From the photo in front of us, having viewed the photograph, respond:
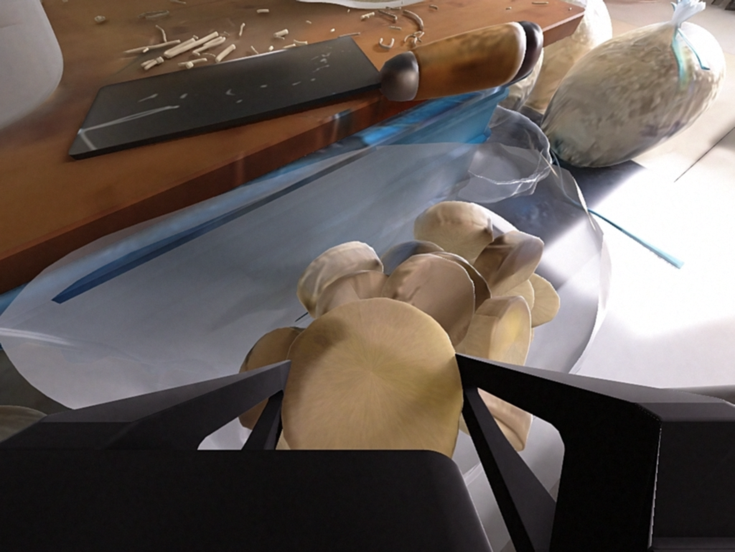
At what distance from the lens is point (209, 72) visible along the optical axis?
157mm

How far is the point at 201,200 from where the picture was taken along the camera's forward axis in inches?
4.91

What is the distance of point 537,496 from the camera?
0.069 m

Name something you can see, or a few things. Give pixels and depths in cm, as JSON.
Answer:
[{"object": "dark cleaver", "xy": [125, 126], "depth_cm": 12.8}]

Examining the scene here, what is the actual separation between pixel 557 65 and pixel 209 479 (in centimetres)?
82.9

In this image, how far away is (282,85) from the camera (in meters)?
0.147

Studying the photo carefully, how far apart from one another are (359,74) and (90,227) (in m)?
0.165

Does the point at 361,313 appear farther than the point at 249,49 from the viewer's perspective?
No

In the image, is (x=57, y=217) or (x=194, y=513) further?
(x=57, y=217)

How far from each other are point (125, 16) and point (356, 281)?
32.0 centimetres

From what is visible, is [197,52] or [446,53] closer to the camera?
[446,53]

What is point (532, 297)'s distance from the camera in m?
0.253

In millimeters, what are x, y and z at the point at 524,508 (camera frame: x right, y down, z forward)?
(44, 66, 67)

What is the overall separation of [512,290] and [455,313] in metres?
0.113

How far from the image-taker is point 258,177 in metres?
0.136

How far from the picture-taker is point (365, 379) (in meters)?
0.101

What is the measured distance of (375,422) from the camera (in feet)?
0.296

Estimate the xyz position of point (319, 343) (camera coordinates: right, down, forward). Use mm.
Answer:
(-23, 32, 113)
